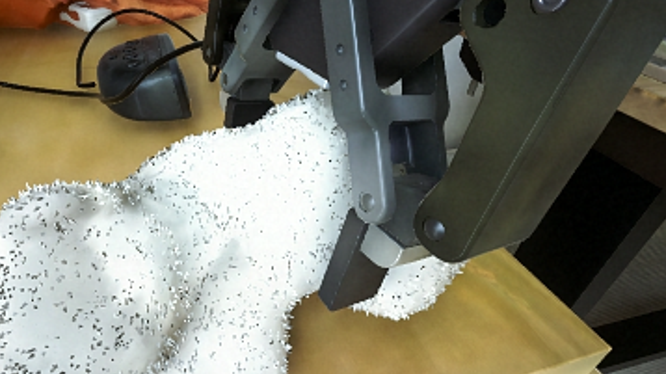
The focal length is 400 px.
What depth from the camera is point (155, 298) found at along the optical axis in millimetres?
97

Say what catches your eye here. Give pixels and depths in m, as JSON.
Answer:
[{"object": "teddy bear", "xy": [198, 293], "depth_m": 0.113}]

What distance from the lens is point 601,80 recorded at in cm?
7.9

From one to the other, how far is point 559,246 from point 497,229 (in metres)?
0.612

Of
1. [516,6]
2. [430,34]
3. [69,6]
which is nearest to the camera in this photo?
[516,6]

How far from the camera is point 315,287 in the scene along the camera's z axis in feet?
0.462

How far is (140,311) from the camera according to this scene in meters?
0.094

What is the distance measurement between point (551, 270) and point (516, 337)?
1.764 ft

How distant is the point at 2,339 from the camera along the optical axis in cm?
8.1

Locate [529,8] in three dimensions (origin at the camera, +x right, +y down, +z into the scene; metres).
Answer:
(0.031, -0.030, 0.074)

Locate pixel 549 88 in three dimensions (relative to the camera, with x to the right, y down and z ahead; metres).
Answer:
(0.033, -0.017, 0.074)

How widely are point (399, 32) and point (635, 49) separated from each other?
1.61 inches

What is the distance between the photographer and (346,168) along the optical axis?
0.131 metres

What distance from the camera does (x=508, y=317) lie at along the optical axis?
0.602 feet

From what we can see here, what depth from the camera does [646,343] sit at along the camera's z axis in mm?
1021

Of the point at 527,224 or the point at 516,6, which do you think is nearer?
the point at 516,6

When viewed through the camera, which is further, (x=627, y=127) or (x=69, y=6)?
(x=627, y=127)

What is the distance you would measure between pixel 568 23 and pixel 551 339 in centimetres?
14.2
